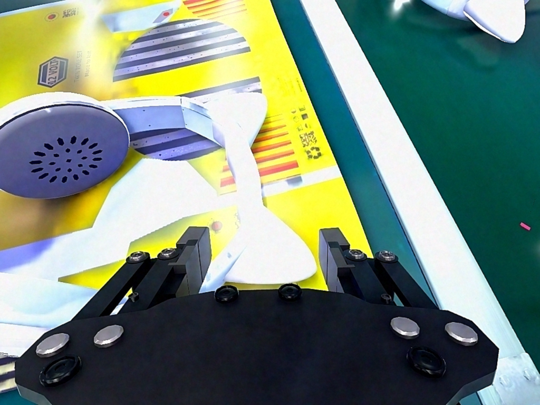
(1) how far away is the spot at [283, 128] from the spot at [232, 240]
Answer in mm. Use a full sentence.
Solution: The direct distance between the spot at [232, 240] and the spot at [283, 128] works out to 132mm.
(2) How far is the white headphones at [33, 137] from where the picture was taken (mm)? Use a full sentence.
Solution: Relative to the camera, the white headphones at [33, 137] sit at a depth of 191mm.
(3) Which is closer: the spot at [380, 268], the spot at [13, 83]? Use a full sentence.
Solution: Between the spot at [380, 268] and the spot at [13, 83], the one more in the foreground is the spot at [380, 268].
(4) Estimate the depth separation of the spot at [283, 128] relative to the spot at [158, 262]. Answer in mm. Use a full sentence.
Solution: The extra depth of the spot at [283, 128] over the spot at [158, 262] is 181mm.
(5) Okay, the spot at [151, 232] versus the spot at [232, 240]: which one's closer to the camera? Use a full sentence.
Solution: Measured from the camera, the closer of the spot at [151, 232] and the spot at [232, 240] is the spot at [232, 240].
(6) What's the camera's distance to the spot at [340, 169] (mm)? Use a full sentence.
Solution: Judging by eye, the spot at [340, 169] is 255mm from the camera.
